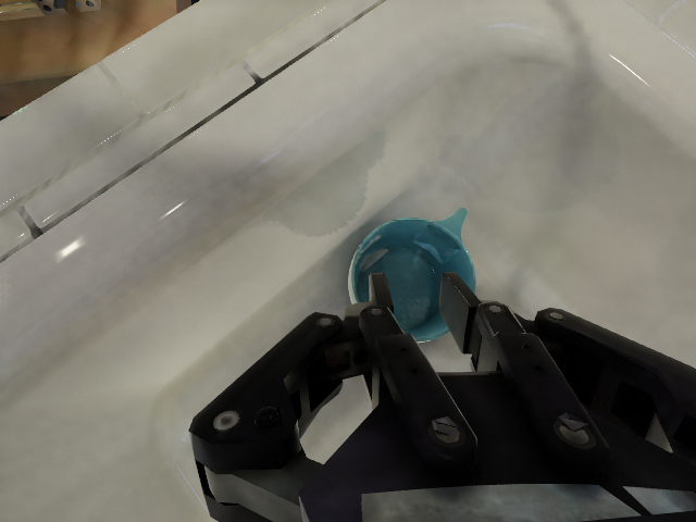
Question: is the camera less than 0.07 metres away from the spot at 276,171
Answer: nope

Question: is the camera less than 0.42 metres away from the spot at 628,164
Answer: yep

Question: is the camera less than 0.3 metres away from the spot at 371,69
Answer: yep

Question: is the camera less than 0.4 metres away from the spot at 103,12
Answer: yep

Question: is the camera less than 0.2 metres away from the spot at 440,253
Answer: nope

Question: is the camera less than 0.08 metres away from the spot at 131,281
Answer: nope

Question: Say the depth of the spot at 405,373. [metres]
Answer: 0.085

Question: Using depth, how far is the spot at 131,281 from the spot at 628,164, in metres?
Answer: 0.249

